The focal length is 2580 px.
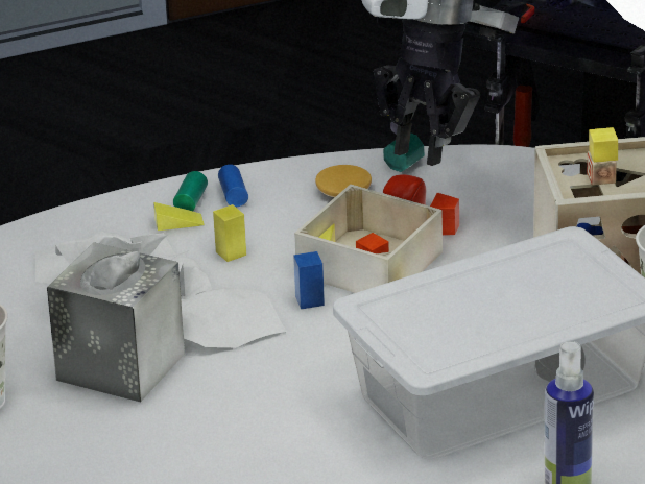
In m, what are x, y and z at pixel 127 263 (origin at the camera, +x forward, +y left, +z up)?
(2.912, 0.219, -0.024)

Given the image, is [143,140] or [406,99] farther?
[143,140]

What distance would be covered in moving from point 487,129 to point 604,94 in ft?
4.664

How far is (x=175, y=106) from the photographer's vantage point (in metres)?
5.000

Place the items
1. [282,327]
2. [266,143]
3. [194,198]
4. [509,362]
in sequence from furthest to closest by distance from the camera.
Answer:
[266,143]
[194,198]
[282,327]
[509,362]

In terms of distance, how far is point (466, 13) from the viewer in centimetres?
303.8

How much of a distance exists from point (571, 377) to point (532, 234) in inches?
22.41

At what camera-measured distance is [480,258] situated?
2.956 metres

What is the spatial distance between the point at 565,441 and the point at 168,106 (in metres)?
2.405

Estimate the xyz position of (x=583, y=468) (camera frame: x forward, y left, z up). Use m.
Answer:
(2.733, -0.277, -0.240)

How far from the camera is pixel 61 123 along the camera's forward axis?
4.957 metres

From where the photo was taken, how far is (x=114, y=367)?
2.933 metres

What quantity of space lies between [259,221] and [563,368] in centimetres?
69.9

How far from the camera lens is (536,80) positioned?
5.046 meters

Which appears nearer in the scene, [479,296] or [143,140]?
[479,296]

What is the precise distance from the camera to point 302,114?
496.0cm

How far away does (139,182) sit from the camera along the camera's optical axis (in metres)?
4.758
